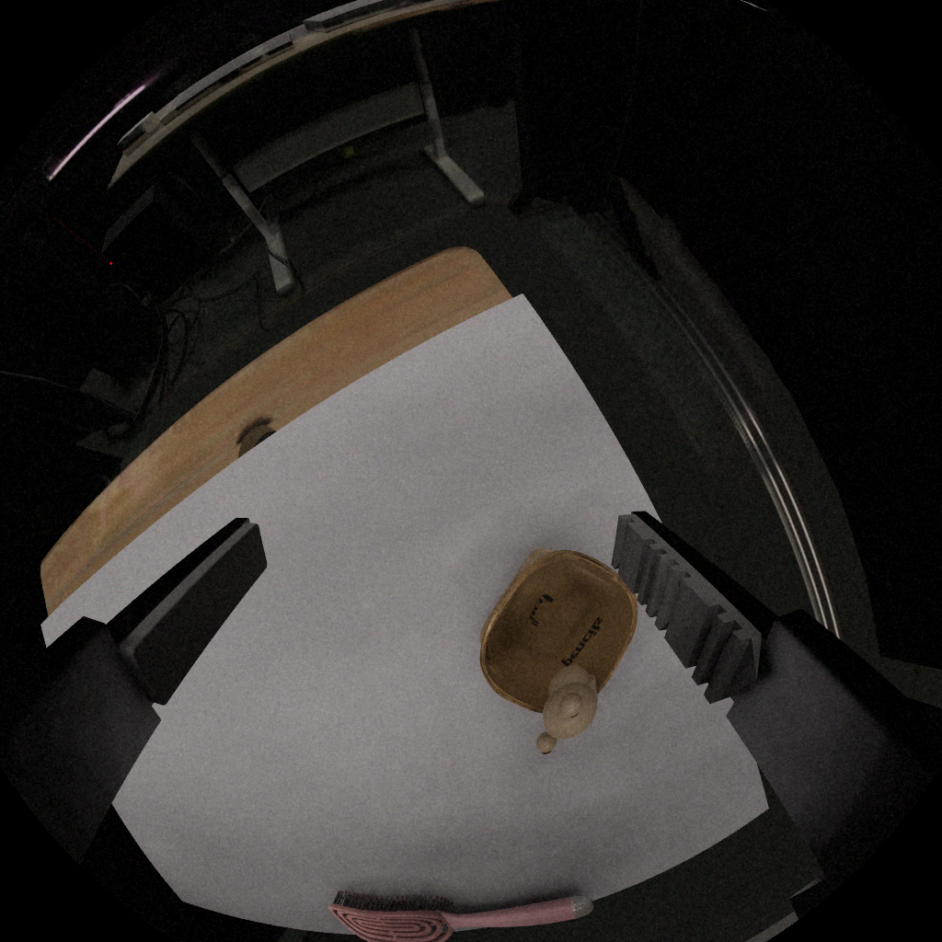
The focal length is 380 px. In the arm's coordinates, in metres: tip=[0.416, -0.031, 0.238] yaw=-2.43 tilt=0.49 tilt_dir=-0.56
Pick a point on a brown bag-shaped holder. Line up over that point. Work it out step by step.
Brown bag-shaped holder: pixel (579, 640)
Going straight down, the gripper lands at: (489, 542)
Gap right in the picture ≈ 0.051 m
Gap up in the picture ≈ -0.060 m
Picture right, in the arm's axes = (cos(yaw), sin(yaw)) = (cos(-2.43), sin(-2.43)) = (-0.757, -0.653)
Picture up, in the arm's axes = (-sin(yaw), cos(yaw)) = (0.653, -0.757)
Move = gap right × picture right + gap up × picture up = 0.051 × (-0.757, -0.653) + (-0.060) × (0.653, -0.757) = (-0.078, 0.012) m
New position = tip + move = (0.416, -0.031) + (-0.078, 0.012) = (0.338, -0.019) m
Distance to move = √((-0.078)² + 0.012²) = 0.079 m
Lined up already (within 0.02 m)? 0.079 ≥ 0.02, so no
